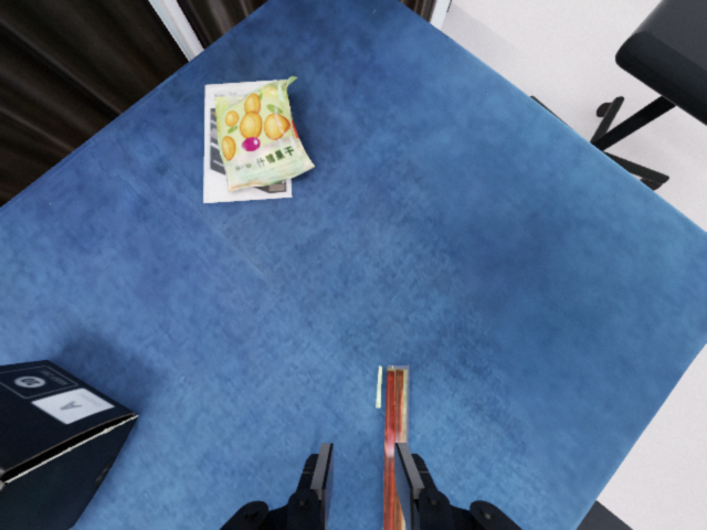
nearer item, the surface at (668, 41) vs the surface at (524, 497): The surface at (524, 497).
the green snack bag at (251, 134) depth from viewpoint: 9.2 inches.
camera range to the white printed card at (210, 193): 9.7 inches.
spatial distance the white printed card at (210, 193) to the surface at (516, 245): 12.4 inches.
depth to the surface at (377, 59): 10.9 inches.
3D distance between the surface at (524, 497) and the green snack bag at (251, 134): 16.0 inches.
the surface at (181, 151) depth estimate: 10.1 inches.
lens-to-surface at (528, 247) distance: 9.5 inches.
